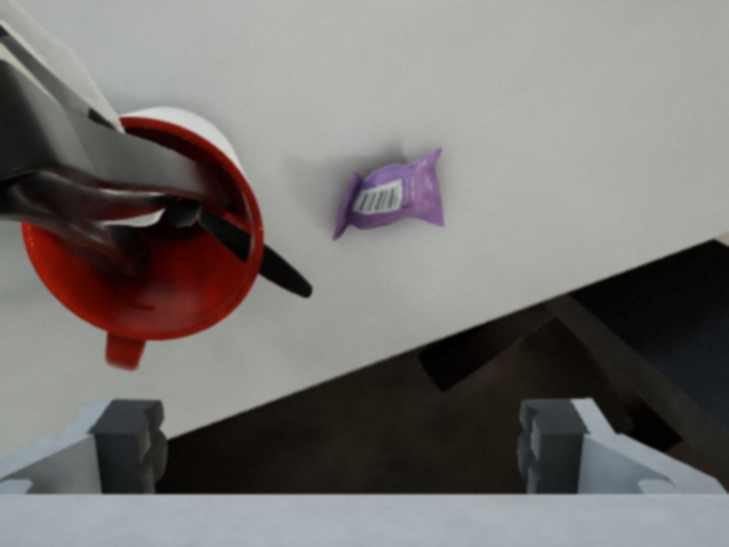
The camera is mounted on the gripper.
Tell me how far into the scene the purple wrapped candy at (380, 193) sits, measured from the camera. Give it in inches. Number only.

15.0

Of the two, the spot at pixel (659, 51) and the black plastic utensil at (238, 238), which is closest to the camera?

black plastic utensil at (238, 238)

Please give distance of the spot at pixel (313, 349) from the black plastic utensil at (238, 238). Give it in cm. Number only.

14.0

